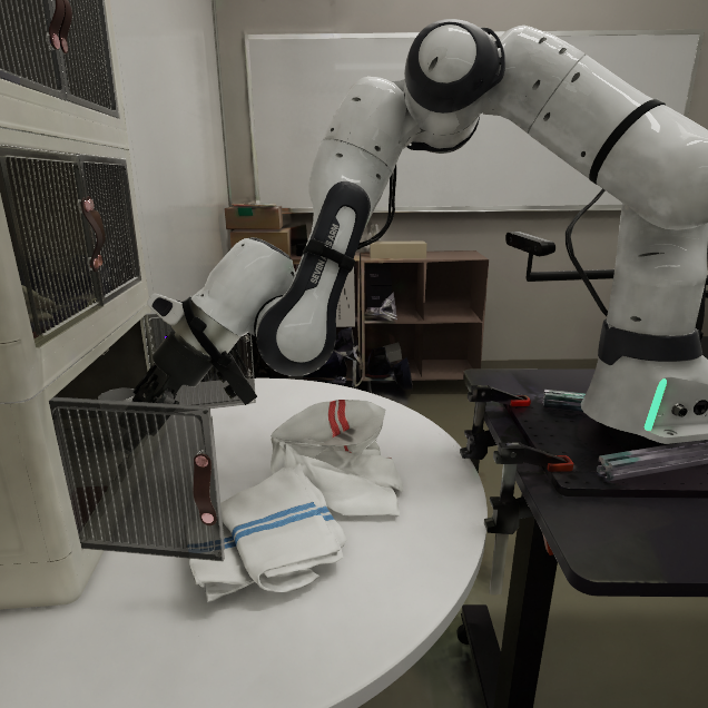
The 3D distance between the point at <363, 510> and the white towel at <348, 485> comes to 45 millimetres.
The distance between the lens and the white towel at <348, 485> is 776 millimetres.
Looking through the camera, the point at <705, 392> is about 694 millimetres away.
For the point at <538, 384> versus the point at <341, 117>, closer to the camera is the point at <341, 117>.
The point at <538, 384> and the point at <332, 347> sit about 545 millimetres from each other.
The range from the camera to the point at <363, 510> is 750 millimetres.
